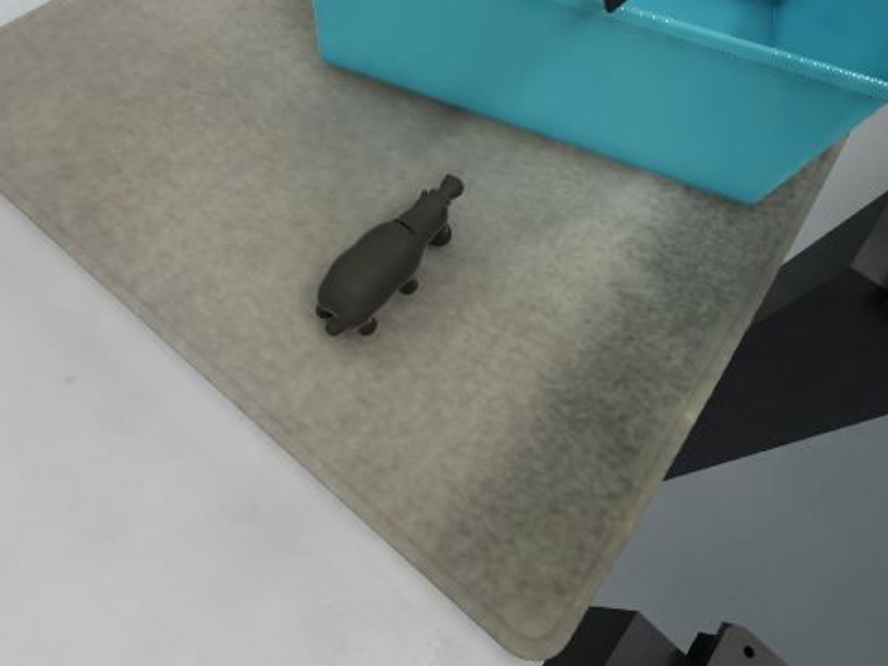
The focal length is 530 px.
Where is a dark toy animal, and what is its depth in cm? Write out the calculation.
Pixel: (391, 243)
Edge pixels: (325, 324), (464, 185)
Size in the image = √((464 - 325)² + (324 - 185)²) = 197 px
Actual size ≈ 10.2 cm
Depth = focal length · actual size / size in the image = 530 · 10.2 / 197 = 27.4 cm
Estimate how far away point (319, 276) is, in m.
0.296
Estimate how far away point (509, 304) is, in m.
0.293
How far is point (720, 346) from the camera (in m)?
0.287
